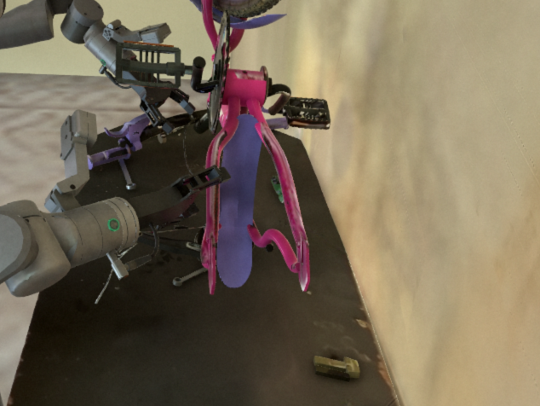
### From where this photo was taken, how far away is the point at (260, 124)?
The depth is 855 mm.

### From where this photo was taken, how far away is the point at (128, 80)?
The depth is 735 mm.

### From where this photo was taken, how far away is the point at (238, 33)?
The depth is 1231 mm.

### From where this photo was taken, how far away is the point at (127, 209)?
The depth is 609 mm.

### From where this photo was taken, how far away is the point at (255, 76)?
The depth is 879 mm.

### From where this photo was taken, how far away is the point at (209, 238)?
The depth is 704 mm.

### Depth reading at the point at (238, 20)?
It's about 1207 mm away.

